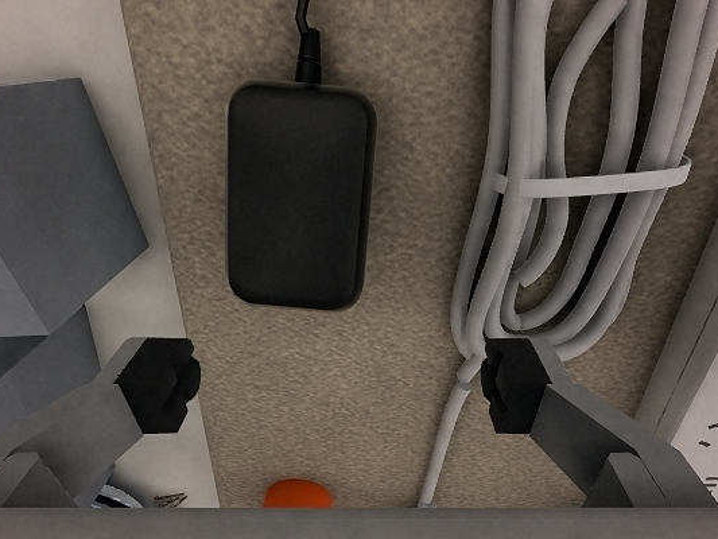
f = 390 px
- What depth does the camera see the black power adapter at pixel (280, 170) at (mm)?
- 123 mm
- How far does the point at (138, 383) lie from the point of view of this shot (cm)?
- 8.7 cm
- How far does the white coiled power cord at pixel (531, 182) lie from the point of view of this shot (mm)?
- 130 mm
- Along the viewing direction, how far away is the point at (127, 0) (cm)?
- 13.3 cm
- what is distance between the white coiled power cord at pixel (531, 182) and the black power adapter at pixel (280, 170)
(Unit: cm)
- 8.4 cm
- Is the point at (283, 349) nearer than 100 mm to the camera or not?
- nope
